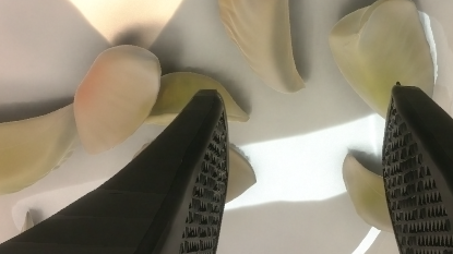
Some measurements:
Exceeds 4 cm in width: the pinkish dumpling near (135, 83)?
no
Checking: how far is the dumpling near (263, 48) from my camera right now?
18.4 cm
